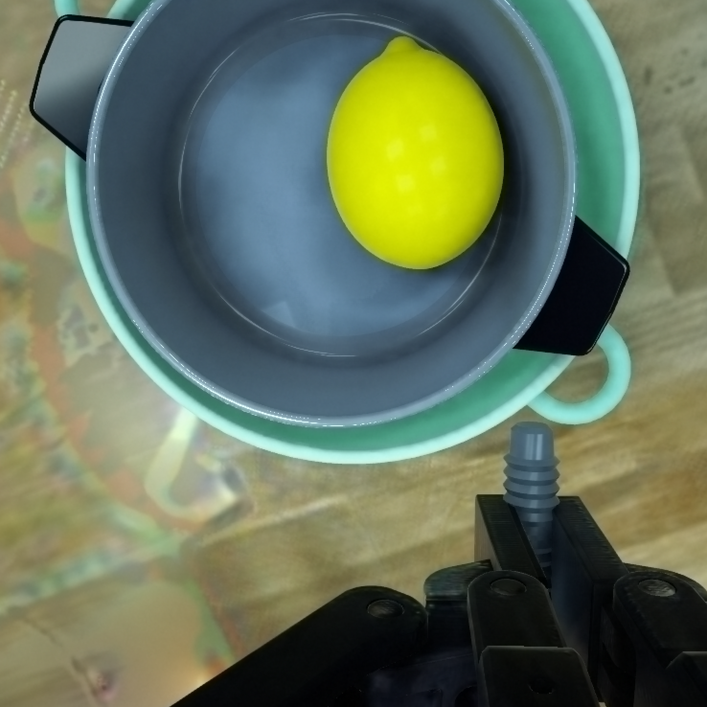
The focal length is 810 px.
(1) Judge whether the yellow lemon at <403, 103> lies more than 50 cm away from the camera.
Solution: No
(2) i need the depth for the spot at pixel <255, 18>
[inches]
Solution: Somewhere near 9.6 in.
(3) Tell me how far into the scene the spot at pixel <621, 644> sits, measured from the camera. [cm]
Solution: It's about 11.8 cm away.
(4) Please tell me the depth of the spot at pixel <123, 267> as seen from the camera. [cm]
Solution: Its depth is about 21.5 cm.
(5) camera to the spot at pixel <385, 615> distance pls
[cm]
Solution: Maybe 11.2 cm.
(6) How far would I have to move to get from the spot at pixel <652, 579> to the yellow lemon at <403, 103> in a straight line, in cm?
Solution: Roughly 13.5 cm in a straight line.
